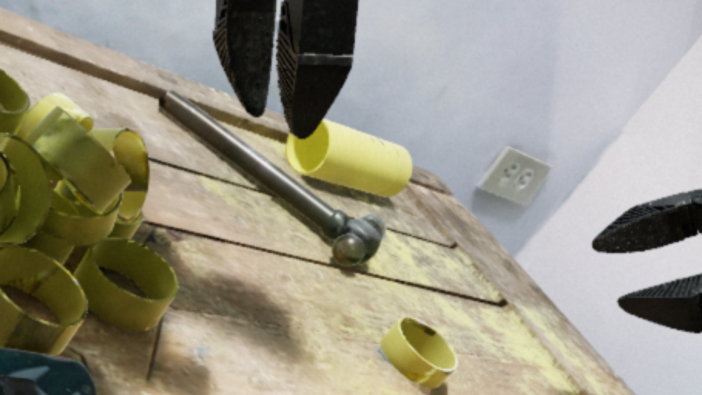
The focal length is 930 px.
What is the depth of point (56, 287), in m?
0.45
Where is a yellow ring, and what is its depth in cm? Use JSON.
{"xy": [90, 175], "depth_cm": 44.1}
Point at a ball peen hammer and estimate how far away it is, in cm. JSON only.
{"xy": [366, 233], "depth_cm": 72.0}
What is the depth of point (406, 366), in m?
0.63
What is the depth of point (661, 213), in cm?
69.2
